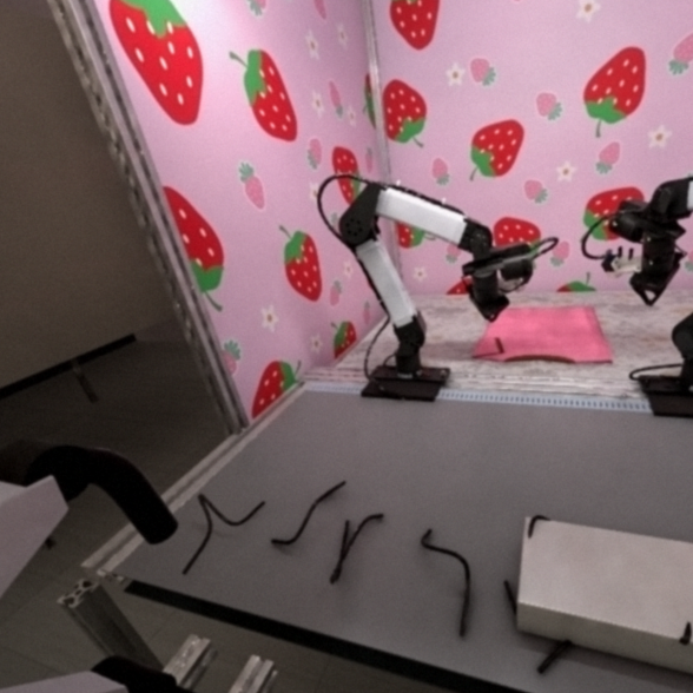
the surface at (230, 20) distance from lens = 36 inches
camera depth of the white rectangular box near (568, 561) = 15 inches
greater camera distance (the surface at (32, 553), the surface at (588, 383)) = the surface at (588, 383)
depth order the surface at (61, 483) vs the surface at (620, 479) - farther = the surface at (620, 479)
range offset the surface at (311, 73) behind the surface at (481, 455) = 21 inches
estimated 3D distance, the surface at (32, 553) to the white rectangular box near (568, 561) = 19 inches
